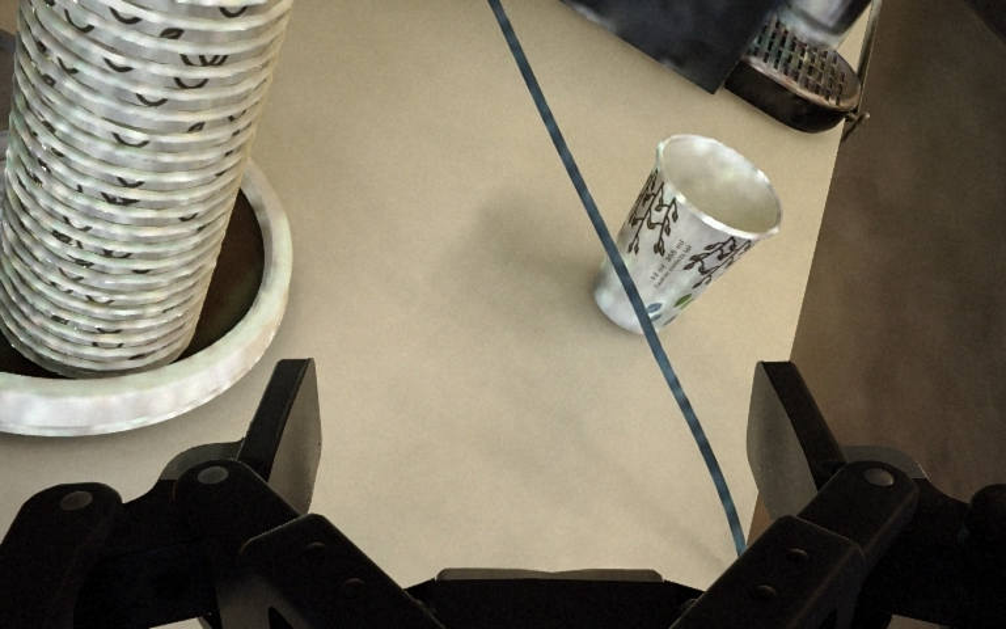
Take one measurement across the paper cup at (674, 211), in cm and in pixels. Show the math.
Real size ≈ 7.4 cm
Opposite edges: (647, 179), (725, 271)
Size in pixels = √((725 − 647)² + (271 − 179)²) = 121 px
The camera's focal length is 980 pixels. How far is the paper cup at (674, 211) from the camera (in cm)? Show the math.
Distance = focal length × real size / size in pixels = 980 × 7.4 / 121 = 59.9 cm
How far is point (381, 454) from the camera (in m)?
0.505
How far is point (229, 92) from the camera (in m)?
0.342
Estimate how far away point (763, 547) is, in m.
0.126
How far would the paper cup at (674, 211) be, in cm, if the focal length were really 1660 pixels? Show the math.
Distance = focal length × real size / size in pixels = 1660 × 7.4 / 121 = 101.5 cm
